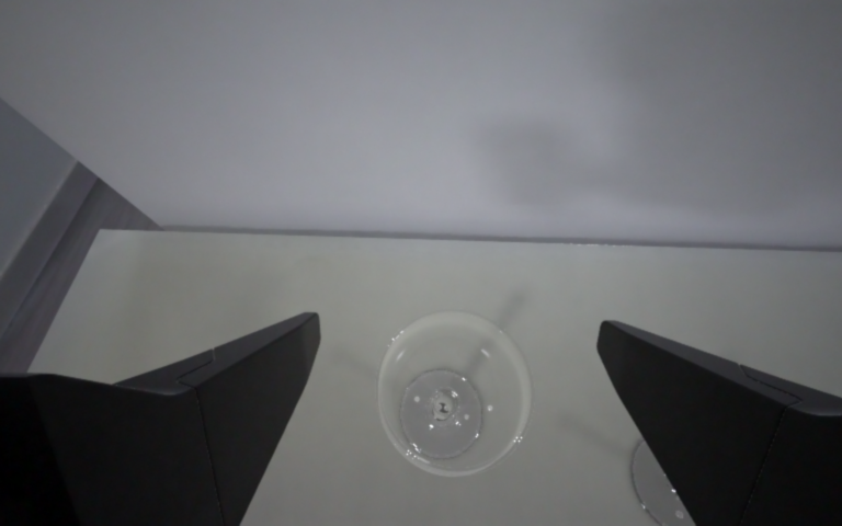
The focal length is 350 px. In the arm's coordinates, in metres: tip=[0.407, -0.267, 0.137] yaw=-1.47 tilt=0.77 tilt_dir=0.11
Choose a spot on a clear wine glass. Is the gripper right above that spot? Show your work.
Clear wine glass: at (441, 378)
Going straight down, the gripper lands at: (446, 372)
Gap right in the picture ≈ -0.002 m
Gap up in the picture ≈ -0.003 m
Picture right, in the arm's axes = (cos(yaw), sin(yaw)) = (cos(-1.47), sin(-1.47)) = (0.101, -0.995)
Picture up, in the arm's axes = (-sin(yaw), cos(yaw)) = (0.995, 0.101)
Move = gap right · picture right + gap up · picture up = -0.002 · (0.101, -0.995) + (-0.003) · (0.995, 0.101) = (-0.003, 0.002) m
Goal = tip + move = (0.407, -0.267) + (-0.003, 0.002) = (0.404, -0.265) m
Length of the move = √((-0.003)² + 0.002²) = 0.004 m
Lined up (within 0.02 m)? 0.004 < 0.02, so yes
